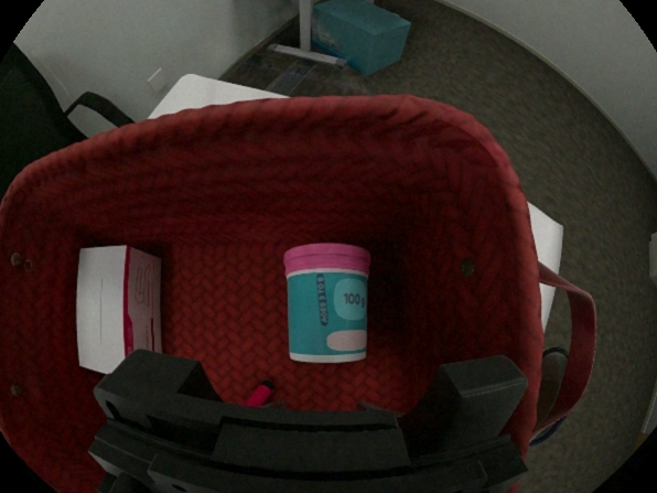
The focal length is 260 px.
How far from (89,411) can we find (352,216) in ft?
1.09

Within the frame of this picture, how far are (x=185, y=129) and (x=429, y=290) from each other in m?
0.18

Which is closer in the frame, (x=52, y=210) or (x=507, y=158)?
(x=507, y=158)

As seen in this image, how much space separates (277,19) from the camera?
4.068 feet

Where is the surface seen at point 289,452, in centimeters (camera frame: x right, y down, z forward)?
(-0.6, 3.0, 3.0)

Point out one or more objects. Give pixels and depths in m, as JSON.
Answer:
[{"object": "white box", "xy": [103, 317], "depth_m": 0.174}]

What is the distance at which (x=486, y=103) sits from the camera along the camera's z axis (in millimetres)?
1258

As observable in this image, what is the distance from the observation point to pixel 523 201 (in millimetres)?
94

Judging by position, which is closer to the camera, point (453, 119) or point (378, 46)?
point (453, 119)

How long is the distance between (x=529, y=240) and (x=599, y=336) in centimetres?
189.1

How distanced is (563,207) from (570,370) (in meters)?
1.63

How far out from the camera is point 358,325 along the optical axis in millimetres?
170

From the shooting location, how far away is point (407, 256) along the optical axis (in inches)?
8.59

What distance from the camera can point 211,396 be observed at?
51 millimetres

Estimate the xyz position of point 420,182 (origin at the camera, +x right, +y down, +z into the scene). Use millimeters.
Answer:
(57, -40, 153)

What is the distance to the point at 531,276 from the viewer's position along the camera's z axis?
0.09m

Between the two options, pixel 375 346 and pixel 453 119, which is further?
pixel 375 346

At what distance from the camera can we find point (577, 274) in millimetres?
1014
